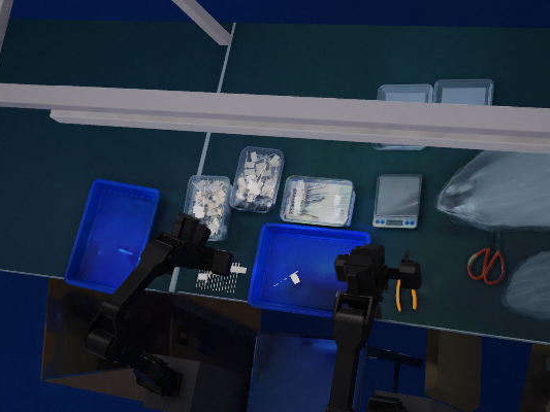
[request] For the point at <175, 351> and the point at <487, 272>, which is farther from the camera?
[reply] point at <175, 351>
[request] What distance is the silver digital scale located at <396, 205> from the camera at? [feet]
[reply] 8.7
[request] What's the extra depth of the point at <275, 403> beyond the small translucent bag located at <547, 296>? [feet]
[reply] 1.6
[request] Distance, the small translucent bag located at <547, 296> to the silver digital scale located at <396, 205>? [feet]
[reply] 1.4
